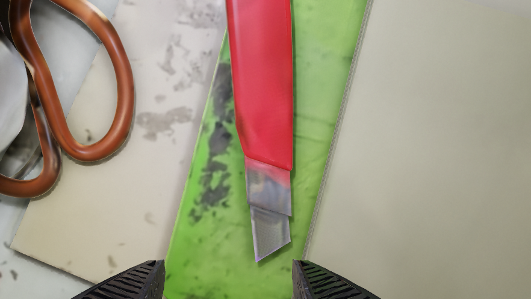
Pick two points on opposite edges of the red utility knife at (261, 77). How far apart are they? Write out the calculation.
Actual size: about 2.9 cm
Edges: (231, 79), (293, 76)
Apparent size = sqrt((293 - 231)^2 + (79 - 76)^2) = 62 px
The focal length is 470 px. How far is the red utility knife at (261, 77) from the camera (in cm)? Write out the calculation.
Distance = focal length * actual size / apparent size = 470 * 2.9 / 62 = 22.0 cm
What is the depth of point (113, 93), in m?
0.245
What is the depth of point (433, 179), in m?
0.234
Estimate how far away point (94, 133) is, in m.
0.245
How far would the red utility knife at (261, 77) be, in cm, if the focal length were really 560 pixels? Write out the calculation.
Distance = focal length * actual size / apparent size = 560 * 2.9 / 62 = 26.2 cm
